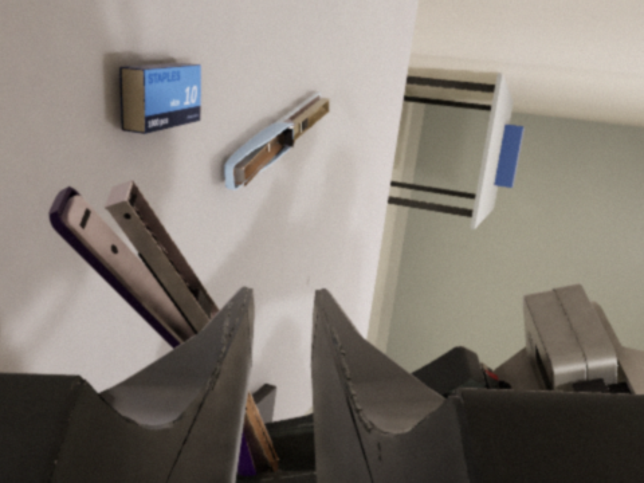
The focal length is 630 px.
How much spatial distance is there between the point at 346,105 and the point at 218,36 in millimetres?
269

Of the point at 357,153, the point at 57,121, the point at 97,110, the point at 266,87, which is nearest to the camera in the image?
the point at 57,121

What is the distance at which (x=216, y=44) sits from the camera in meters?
0.360

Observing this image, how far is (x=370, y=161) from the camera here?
2.445 feet

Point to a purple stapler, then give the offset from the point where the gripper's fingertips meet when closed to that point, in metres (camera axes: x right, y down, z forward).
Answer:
[185, 306], offset (-0.036, 0.012, 0.063)

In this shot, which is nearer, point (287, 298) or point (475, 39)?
point (287, 298)

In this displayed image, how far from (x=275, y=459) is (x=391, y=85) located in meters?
0.567

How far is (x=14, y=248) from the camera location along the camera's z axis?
243 millimetres

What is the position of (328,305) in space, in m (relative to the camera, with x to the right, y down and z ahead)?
(0.001, 0.013, 0.133)

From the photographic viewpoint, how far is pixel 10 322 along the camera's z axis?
0.814ft

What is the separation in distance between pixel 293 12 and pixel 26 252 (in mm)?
282

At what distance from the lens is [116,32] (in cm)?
27.6

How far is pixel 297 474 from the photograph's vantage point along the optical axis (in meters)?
0.266

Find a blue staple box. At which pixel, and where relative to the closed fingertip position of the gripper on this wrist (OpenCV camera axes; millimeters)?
(145, 108), offset (-70, -70, 136)

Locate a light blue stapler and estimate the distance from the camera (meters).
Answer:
(239, 165), 0.389 meters

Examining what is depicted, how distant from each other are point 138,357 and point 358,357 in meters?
0.266

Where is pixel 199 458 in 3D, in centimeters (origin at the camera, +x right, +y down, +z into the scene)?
(-1.6, 2.9, 8.3)

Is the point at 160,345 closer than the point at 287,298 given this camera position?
Yes

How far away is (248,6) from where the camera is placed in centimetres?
38.8

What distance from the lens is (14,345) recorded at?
252mm
